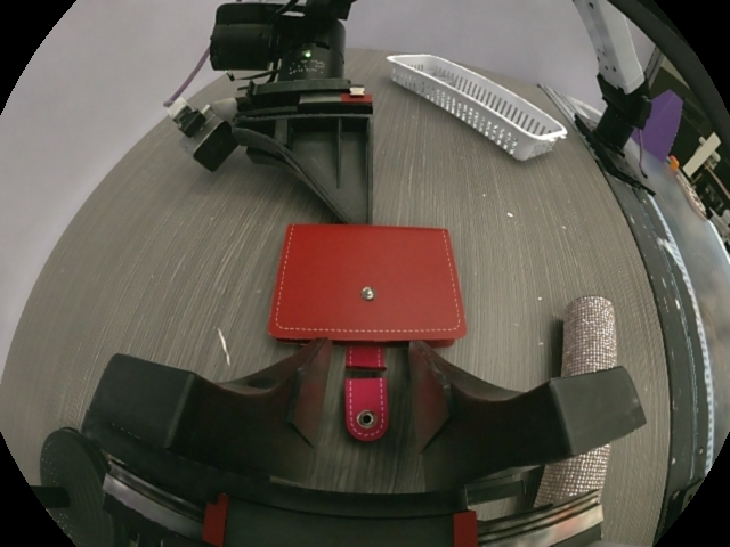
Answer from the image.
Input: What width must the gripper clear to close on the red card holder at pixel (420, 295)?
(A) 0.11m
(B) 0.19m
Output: (A)
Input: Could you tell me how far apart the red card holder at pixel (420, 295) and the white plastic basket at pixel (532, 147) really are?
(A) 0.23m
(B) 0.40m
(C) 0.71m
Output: (A)
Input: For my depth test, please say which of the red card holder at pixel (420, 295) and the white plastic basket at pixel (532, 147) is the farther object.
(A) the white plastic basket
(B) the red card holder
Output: (A)
